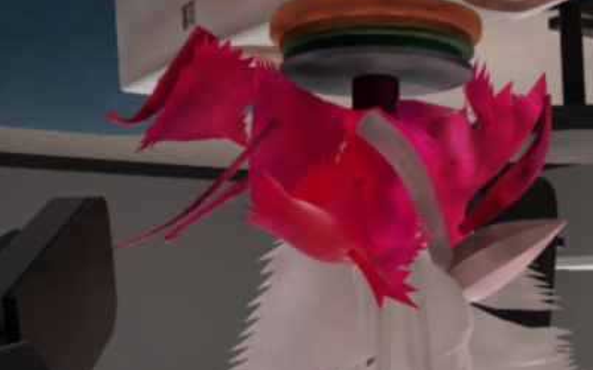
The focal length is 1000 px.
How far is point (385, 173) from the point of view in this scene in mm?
210

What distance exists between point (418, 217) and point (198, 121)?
0.175ft

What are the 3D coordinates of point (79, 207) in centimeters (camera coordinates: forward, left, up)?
(14.3, 3.0, -0.3)

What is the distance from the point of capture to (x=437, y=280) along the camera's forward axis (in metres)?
0.206

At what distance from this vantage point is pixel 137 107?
556 millimetres

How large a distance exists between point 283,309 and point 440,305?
0.033 meters

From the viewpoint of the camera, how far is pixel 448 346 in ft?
0.655

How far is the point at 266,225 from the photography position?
0.185m

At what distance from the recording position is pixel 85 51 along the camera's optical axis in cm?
43.3

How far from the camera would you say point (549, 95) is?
0.221 meters

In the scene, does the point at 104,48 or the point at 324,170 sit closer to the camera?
the point at 324,170

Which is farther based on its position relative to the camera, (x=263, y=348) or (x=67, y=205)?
(x=263, y=348)

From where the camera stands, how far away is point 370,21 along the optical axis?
0.197 metres

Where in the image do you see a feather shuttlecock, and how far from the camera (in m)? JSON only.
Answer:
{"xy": [397, 232], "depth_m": 0.209}

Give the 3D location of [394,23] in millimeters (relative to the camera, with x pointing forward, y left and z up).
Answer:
(197, -19, 32)

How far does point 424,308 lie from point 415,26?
0.190 ft

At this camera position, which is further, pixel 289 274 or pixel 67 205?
pixel 289 274

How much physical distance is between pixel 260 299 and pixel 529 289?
6.5 centimetres
